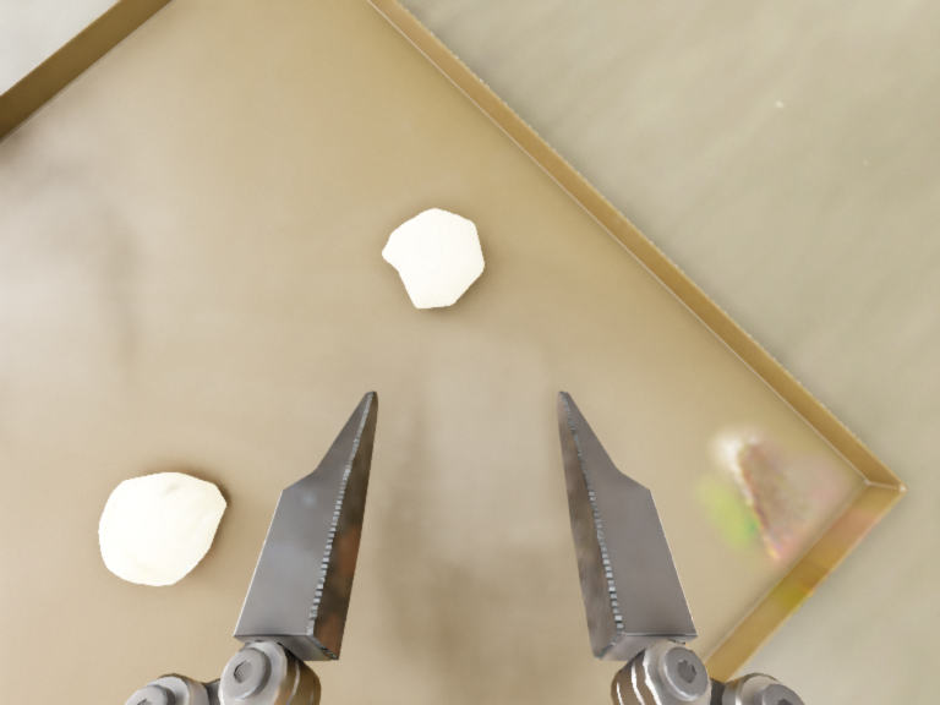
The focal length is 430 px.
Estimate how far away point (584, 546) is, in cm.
9.2
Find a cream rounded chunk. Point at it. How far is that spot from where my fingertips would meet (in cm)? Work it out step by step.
Where the fingertips would meet: at (467, 394), depth ≈ 12.1 cm
Cream rounded chunk: at (433, 240), depth ≈ 16.7 cm
Ahead = object depth − fingertip depth = 16.7 − 12.1 = 4.6 cm
Right of the fingertips ≈ -1.3 cm
Down from the fingertips ≈ -5.5 cm
Distance = √(ahead² + right² + down²) = √(4.6² + (-1.3)² + (-5.5)²) = 7.3 cm
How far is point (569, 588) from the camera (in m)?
0.174
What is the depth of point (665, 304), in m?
0.187
